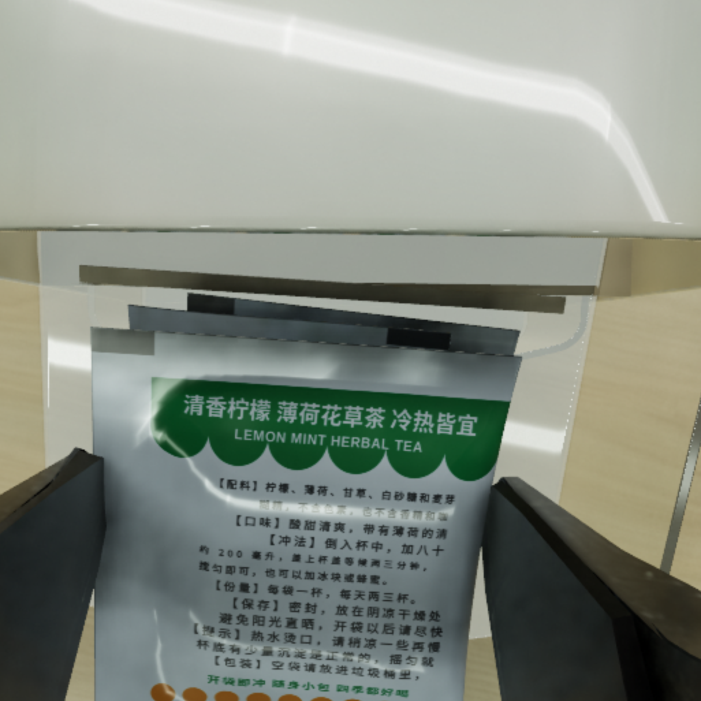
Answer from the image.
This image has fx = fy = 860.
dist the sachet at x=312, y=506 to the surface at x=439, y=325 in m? From the sachet at x=312, y=506 to the surface at x=439, y=325 it is 0.053 m.
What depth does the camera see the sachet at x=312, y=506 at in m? Measured from the camera, the sachet at x=312, y=506 is 0.141 m away.
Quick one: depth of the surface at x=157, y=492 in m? The range from the camera to the surface at x=157, y=492 is 0.144 m.
